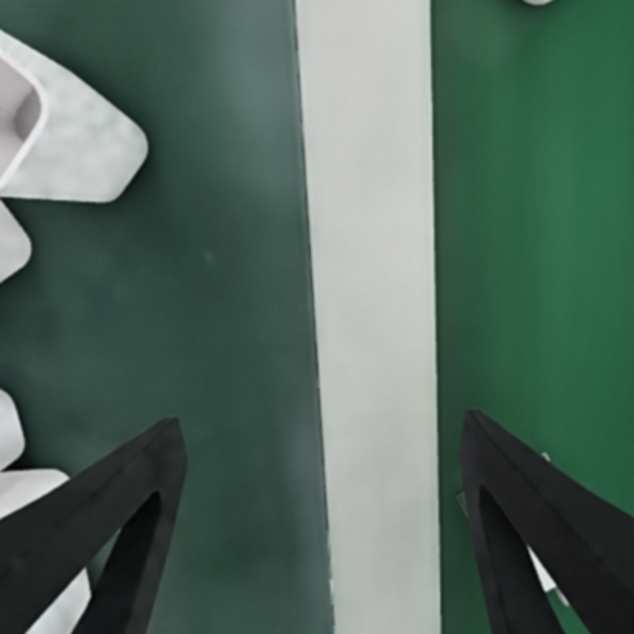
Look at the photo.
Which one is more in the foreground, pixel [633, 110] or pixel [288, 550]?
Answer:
pixel [633, 110]
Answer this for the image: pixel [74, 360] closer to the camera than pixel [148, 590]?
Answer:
No.
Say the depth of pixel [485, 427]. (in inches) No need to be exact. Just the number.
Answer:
3
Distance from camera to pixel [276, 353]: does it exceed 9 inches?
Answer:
No.
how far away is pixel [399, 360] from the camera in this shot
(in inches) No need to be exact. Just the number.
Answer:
6
